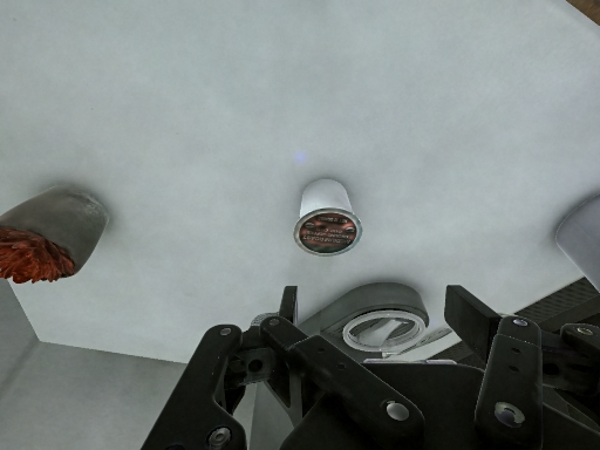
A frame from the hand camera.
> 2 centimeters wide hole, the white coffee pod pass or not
No
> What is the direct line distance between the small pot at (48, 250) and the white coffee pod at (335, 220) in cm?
Around 20.2 centimeters
